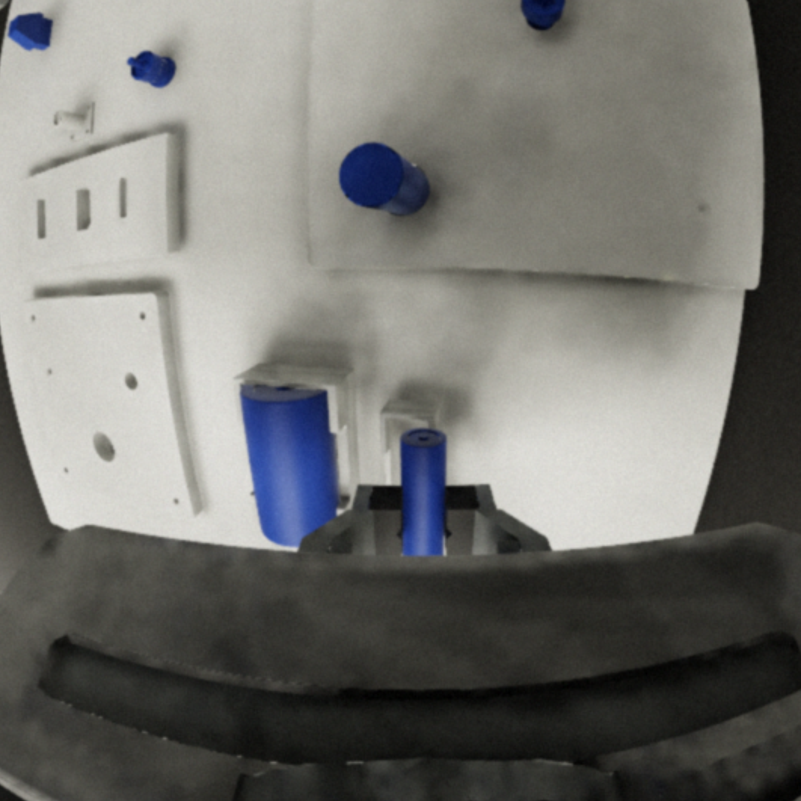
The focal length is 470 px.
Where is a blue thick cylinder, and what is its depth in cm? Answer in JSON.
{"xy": [300, 472], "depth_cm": 15.1}
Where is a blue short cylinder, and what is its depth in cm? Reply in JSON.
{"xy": [362, 178], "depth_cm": 10.2}
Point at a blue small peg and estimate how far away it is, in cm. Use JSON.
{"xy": [38, 35], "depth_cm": 14.1}
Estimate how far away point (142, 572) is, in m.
0.083
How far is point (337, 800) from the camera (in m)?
0.035
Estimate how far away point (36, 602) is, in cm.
6.7
